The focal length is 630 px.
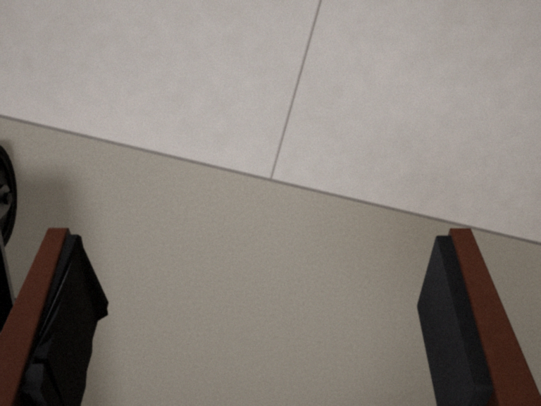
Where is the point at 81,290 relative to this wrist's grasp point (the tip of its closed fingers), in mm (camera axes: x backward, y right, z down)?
(7, -37, 3)

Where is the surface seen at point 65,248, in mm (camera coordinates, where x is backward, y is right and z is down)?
(-128, -42, 9)

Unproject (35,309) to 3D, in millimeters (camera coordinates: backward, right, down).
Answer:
(-116, -43, 20)

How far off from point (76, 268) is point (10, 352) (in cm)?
2.4

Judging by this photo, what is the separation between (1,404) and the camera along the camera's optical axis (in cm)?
10.3

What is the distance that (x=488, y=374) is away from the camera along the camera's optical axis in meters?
0.107

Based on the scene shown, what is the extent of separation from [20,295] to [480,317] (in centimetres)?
8.6

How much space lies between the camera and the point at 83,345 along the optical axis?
0.438 ft

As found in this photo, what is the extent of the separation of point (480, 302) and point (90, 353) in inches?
3.27

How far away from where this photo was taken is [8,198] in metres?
1.008

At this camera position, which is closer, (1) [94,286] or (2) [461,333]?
(2) [461,333]

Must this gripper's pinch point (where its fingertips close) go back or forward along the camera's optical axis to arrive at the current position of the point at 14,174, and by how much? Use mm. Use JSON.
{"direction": "forward", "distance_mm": 953}

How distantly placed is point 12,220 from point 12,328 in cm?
105.1

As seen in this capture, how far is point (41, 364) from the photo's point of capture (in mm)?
108

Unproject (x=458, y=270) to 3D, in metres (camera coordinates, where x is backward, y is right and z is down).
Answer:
(-0.124, 0.037, 0.013)

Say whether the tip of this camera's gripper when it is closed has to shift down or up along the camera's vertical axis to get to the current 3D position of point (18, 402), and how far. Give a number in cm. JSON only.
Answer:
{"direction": "down", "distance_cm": 1.8}

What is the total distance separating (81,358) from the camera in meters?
0.132

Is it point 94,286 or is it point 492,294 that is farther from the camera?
point 94,286

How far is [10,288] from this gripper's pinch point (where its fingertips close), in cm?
81.9

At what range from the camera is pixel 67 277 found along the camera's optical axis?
12.3cm

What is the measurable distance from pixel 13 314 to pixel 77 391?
2.4 centimetres

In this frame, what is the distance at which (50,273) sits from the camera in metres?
0.122

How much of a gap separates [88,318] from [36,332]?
24 mm

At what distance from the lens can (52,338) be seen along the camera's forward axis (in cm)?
11.3
